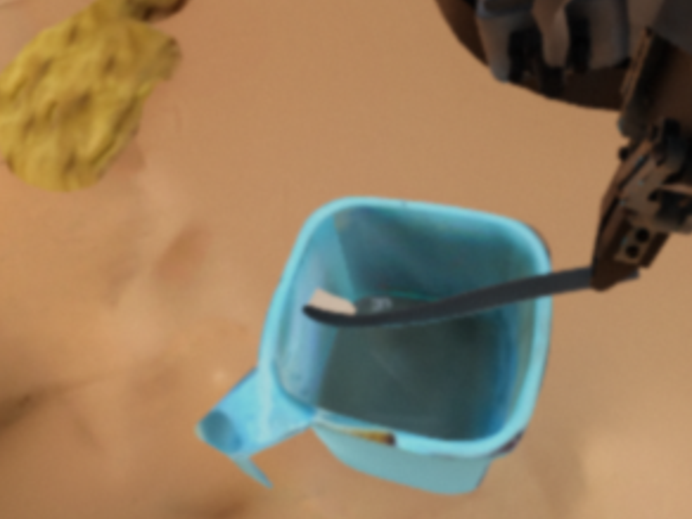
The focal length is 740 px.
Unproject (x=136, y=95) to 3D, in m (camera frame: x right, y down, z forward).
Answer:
(-0.171, -0.132, 0.651)

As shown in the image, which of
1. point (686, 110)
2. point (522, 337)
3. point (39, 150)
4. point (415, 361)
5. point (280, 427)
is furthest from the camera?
point (39, 150)

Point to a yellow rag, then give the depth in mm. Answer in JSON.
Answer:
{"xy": [77, 122], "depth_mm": 633}

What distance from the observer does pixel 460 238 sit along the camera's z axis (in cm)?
41.4

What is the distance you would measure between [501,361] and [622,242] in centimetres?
17.5

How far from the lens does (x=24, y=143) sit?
2.102 feet

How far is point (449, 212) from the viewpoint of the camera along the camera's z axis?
0.404m

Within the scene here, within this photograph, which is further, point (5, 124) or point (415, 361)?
point (5, 124)

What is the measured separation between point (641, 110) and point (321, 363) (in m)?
0.248

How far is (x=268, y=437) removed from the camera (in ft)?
1.141

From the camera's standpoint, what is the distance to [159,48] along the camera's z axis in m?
0.687

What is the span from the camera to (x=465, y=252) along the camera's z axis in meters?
0.423

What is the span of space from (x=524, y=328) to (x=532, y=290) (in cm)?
7.0

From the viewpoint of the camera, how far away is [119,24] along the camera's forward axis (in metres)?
0.701

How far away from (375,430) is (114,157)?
0.388 m

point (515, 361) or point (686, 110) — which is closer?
point (686, 110)

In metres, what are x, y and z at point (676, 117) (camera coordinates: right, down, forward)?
(0.103, -0.044, 0.227)

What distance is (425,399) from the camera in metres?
0.434

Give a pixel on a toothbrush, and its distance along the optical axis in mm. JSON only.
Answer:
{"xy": [325, 306], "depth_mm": 395}
